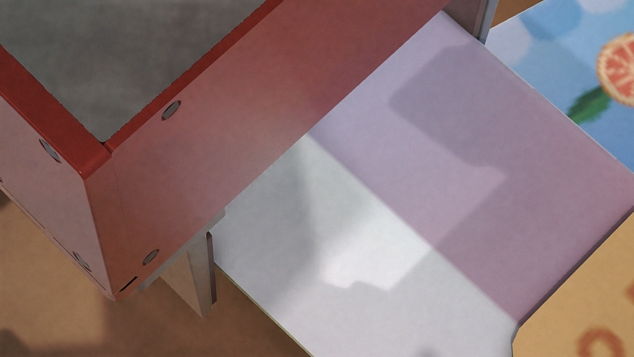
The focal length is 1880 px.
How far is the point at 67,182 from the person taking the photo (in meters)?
0.32

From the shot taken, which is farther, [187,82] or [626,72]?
[626,72]

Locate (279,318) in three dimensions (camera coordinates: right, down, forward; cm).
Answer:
(-0.9, 3.4, 45.3)

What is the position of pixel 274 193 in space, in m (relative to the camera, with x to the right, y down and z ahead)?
(-0.010, 0.004, 0.465)

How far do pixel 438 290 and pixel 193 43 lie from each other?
16.1 centimetres

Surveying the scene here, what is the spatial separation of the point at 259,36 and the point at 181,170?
3.4 cm

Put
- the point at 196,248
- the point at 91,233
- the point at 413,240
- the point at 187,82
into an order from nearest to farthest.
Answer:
the point at 187,82 < the point at 91,233 < the point at 196,248 < the point at 413,240

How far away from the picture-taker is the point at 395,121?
1.550 feet

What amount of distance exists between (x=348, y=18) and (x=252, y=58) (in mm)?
32

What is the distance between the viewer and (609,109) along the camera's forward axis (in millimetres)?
630

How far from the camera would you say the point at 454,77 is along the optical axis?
0.48m

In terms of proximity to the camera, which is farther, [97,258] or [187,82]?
[97,258]

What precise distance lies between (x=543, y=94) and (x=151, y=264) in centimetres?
29.0

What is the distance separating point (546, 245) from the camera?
1.508 ft

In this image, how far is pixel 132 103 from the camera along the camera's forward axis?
1.004 feet

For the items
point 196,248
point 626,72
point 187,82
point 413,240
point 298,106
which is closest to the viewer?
point 187,82

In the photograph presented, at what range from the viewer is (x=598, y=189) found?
0.47 metres

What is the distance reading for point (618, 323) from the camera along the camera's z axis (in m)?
0.45

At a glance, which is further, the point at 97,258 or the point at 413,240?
the point at 413,240

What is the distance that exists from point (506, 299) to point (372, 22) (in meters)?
0.12

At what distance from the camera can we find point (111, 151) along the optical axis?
0.996ft

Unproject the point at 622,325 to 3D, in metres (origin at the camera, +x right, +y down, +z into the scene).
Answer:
(0.073, 0.035, 0.449)

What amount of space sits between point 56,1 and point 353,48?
73 mm
